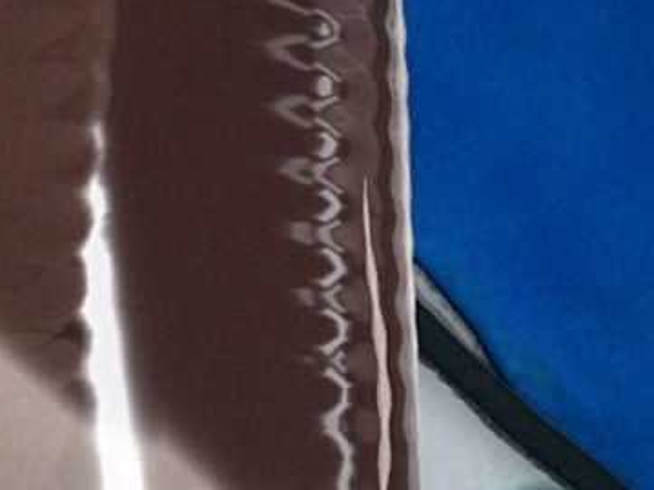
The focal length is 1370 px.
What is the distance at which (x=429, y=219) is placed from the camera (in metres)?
0.255

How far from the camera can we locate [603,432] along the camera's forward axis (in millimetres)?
262

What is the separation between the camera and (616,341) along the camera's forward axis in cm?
26.9

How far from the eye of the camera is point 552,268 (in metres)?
0.264

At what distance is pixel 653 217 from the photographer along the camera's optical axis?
0.275m

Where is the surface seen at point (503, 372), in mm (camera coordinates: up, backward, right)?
(-24, -257, 32)

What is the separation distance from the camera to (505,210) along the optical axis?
261mm

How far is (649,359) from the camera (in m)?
0.271

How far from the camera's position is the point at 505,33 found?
26.7 centimetres

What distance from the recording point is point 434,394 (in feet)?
0.841
